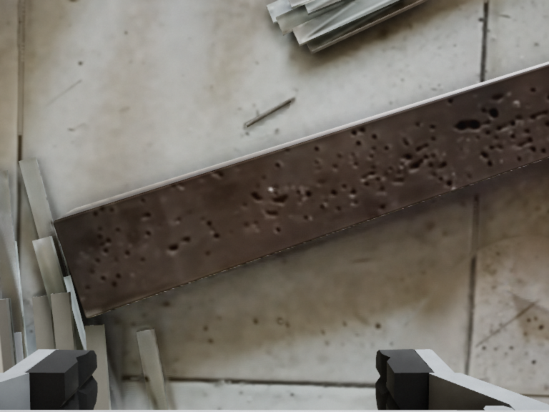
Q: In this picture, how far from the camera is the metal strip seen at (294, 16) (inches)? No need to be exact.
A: 10 in
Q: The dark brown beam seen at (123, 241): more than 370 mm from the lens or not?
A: no
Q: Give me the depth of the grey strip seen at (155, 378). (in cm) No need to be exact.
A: 27 cm
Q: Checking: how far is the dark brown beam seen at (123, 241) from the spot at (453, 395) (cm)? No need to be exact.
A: 20 cm
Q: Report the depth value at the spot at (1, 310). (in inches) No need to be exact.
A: 10 in
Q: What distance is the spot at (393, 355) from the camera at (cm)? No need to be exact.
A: 11 cm
